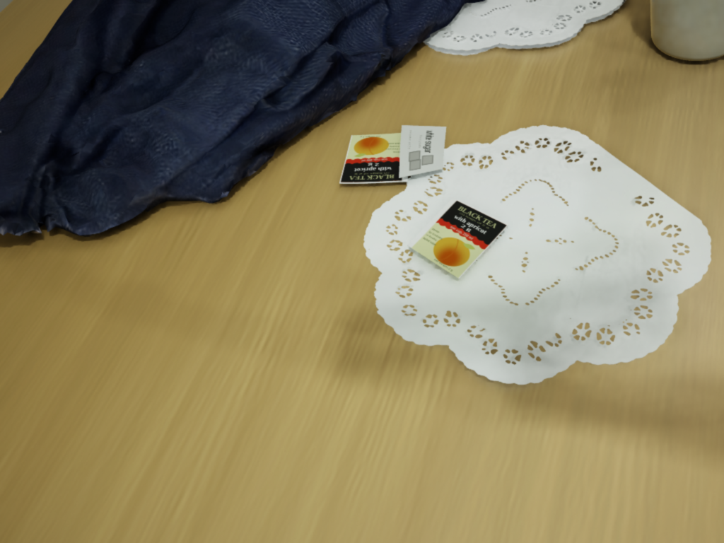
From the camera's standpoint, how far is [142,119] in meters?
0.69

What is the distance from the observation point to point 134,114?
70.0cm

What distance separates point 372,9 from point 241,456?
18.05 inches

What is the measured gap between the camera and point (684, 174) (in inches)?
24.68

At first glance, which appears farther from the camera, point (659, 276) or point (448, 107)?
point (448, 107)

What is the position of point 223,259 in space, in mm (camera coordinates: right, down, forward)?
(-111, -10, 644)

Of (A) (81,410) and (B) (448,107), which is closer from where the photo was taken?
(A) (81,410)

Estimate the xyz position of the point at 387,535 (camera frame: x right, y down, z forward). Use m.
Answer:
(0.015, 0.154, 0.474)

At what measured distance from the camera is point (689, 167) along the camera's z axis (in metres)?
0.63

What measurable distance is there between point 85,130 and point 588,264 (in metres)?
0.43

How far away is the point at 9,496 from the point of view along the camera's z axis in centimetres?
53.1

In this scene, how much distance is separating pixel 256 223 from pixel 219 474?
0.739ft

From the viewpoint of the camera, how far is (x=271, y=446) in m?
0.53

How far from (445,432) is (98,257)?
13.06 inches

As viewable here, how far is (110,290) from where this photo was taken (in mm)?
641

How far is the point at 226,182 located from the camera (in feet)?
2.23

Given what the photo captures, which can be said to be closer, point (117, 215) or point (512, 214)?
point (512, 214)
